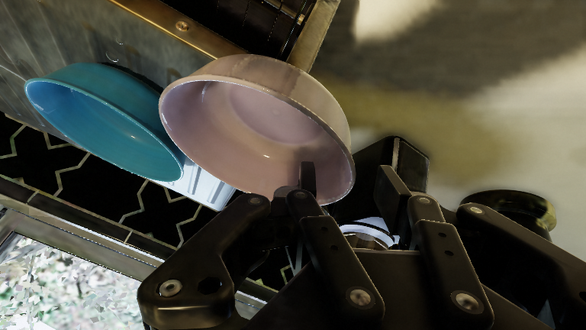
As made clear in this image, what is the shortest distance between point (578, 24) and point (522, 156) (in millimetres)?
238

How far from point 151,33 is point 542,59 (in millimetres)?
434

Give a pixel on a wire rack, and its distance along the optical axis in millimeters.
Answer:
(294, 23), 240 millimeters

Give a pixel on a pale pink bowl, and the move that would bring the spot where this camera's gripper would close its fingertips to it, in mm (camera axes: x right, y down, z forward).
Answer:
(233,130), offset (-72, -33, 46)

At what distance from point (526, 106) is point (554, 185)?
213 millimetres

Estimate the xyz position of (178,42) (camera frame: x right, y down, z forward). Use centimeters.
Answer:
(-6.7, -7.1, 17.1)

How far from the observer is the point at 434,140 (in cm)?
53.2

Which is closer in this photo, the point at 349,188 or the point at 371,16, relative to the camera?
the point at 349,188

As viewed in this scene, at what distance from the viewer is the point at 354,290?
0.232ft

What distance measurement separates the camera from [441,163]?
1.891 feet

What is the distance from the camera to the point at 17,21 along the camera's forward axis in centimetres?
20.3

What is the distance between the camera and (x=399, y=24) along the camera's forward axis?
1.245 feet

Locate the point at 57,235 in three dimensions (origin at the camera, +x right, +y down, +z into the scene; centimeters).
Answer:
(-41.5, 12.4, 51.7)

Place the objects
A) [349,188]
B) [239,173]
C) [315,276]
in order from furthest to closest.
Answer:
1. [239,173]
2. [349,188]
3. [315,276]

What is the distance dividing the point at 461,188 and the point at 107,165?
2.288 ft

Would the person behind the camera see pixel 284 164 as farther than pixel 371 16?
No

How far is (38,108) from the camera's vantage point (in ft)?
0.72

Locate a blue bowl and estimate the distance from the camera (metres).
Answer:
[117,118], 0.266 metres

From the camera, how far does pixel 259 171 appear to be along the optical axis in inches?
8.79

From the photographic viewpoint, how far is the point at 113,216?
0.50 meters
